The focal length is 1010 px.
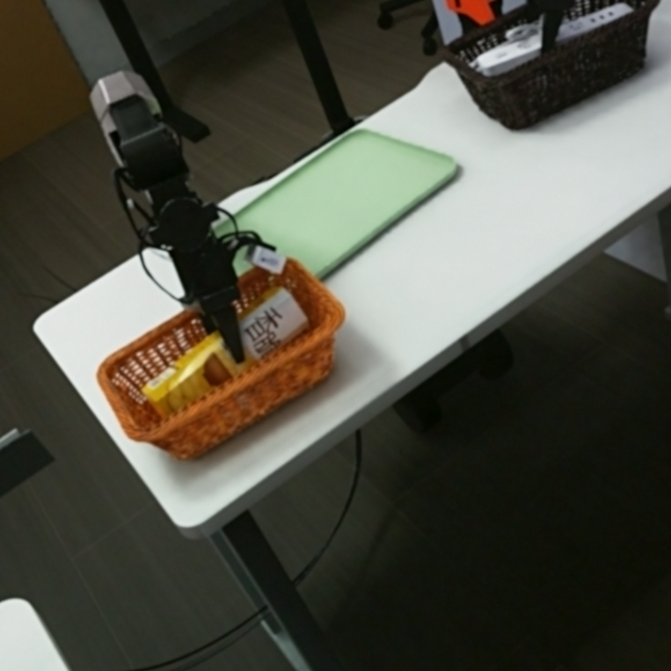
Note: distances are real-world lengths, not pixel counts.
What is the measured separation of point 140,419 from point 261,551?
0.727ft

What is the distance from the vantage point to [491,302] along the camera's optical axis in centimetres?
125.1

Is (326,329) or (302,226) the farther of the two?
(302,226)

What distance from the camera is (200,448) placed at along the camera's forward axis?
47.47 inches

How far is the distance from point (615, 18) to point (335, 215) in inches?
19.95

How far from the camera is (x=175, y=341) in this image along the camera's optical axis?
4.254 ft

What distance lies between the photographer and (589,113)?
1504 millimetres

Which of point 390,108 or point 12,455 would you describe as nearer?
point 12,455

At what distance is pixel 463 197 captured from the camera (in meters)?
1.445

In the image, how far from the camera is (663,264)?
7.373 feet

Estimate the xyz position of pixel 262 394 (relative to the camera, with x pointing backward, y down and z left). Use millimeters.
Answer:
(-1192, 70, 86)

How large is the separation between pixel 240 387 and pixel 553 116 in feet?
2.294

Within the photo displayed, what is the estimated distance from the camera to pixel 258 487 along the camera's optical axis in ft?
3.775

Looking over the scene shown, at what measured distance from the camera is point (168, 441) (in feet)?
3.815

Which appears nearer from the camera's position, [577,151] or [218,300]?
[218,300]

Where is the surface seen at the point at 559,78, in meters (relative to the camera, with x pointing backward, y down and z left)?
(-1.487, -0.377, -0.329)

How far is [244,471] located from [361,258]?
0.391 meters
